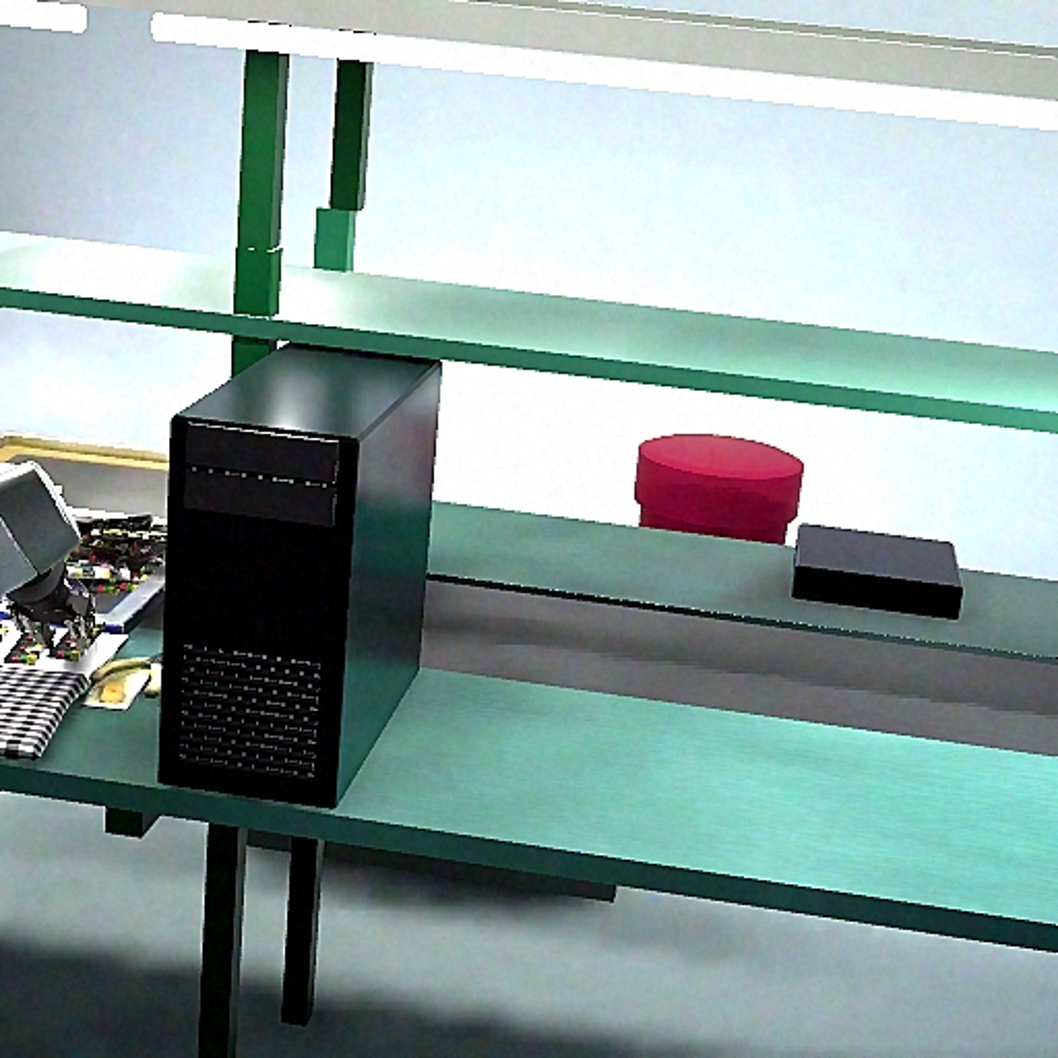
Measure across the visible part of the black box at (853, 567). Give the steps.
Real span ≈ 24.3 cm
Endpoints: (793, 560), (962, 582)
Apparent span = √((962 - 793)² + (582 - 560)²) = 170 px
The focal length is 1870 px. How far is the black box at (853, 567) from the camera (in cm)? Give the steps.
Depth = focal length × real span / apparent span = 1870 × 24.3 / 170 = 267.3 cm
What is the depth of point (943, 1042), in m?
3.03
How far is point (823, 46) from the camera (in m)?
1.80
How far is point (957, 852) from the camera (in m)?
1.95
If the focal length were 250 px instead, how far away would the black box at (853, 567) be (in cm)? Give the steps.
Depth = focal length × real span / apparent span = 250 × 24.3 / 170 = 35.7 cm
